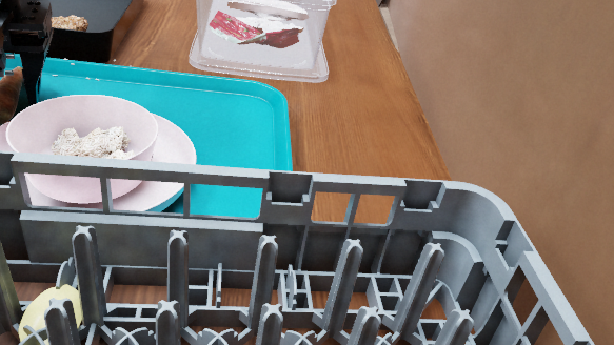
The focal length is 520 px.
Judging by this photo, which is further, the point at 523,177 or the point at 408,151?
the point at 408,151

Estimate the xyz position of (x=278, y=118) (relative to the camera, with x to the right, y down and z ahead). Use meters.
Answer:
(-0.033, -0.062, 0.593)

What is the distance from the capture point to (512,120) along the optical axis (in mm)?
446

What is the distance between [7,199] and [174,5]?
623 millimetres

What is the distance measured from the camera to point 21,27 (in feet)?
1.521

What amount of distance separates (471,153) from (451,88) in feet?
0.360

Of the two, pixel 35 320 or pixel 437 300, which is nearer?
pixel 35 320

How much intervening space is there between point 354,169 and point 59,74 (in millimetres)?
366

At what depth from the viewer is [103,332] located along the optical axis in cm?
32.4

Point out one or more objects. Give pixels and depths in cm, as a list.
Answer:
- clear plastic lid [294, 76]: 69.4 cm
- grey dishwasher rack [464, 241]: 38.3 cm
- white rice [88, 143]: 46.6 cm

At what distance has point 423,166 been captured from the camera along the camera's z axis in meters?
0.579

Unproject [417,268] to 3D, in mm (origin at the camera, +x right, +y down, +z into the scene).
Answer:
(72, 63, 334)

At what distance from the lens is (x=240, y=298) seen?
1.263ft

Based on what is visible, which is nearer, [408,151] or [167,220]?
[167,220]

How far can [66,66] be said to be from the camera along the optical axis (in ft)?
2.010

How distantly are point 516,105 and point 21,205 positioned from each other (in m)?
0.388

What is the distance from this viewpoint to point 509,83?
0.461m

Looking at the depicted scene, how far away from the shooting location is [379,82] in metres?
0.748
